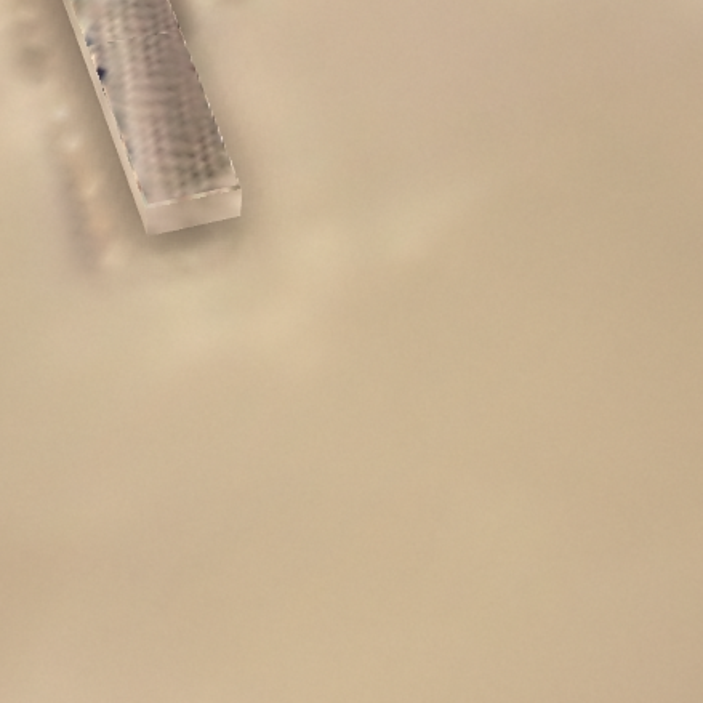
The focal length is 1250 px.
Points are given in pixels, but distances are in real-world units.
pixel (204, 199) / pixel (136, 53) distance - 32 millimetres
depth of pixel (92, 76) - 212 millimetres
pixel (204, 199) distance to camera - 195 millimetres
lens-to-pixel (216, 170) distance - 197 millimetres
